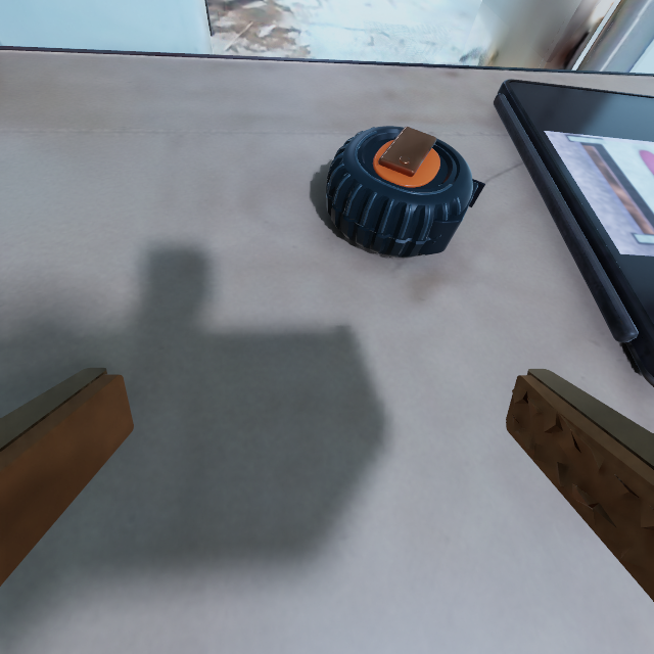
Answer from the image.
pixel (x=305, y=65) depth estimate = 27.6 centimeters.
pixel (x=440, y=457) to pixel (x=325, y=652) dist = 6.9 centimeters.
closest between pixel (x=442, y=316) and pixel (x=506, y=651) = Pixel (x=506, y=651).
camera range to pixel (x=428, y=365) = 14.3 centimeters.
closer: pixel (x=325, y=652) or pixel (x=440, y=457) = Pixel (x=325, y=652).
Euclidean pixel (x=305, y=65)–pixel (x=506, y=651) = 37.1 centimeters.
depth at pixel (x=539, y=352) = 15.2 centimeters.
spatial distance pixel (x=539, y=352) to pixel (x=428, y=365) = 5.5 centimeters.
